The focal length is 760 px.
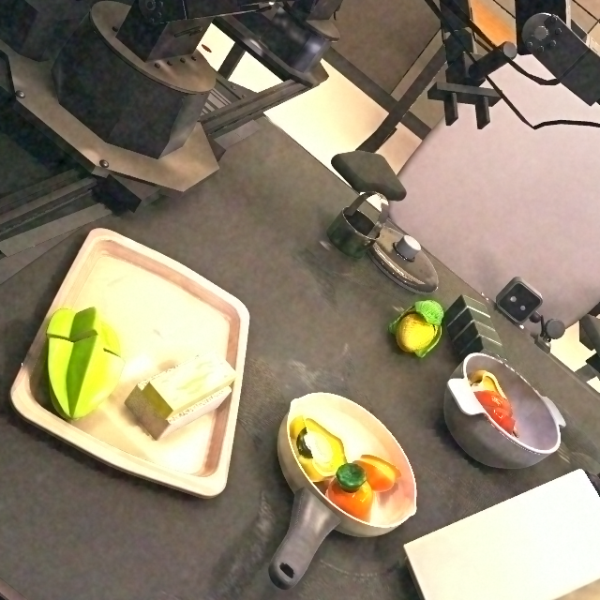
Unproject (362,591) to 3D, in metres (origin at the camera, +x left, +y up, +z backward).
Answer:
(-0.043, -0.199, -0.520)

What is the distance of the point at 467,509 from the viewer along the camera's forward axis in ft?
2.153

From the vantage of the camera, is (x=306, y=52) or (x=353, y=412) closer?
(x=353, y=412)

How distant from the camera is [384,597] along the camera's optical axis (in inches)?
20.79

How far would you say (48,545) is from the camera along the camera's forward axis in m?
0.412

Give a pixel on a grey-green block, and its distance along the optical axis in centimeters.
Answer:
[494, 337], 84.2 centimeters

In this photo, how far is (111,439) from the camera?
1.586ft

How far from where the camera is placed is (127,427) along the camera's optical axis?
49.8 cm

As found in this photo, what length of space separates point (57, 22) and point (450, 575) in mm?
555

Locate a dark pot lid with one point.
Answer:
[396, 263]

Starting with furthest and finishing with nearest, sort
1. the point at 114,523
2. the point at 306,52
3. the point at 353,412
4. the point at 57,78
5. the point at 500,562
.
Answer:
the point at 306,52 → the point at 57,78 → the point at 353,412 → the point at 500,562 → the point at 114,523

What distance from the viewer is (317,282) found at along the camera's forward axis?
0.781m

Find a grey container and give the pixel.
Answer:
[457,409]

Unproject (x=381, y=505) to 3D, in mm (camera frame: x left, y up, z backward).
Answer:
(-62, -158, -586)

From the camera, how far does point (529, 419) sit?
0.769 metres

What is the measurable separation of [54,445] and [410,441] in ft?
1.089

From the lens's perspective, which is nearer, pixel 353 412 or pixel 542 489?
pixel 542 489

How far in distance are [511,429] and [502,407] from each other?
2.2 centimetres

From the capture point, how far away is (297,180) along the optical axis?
929 mm

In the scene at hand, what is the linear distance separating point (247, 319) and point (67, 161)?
216 mm
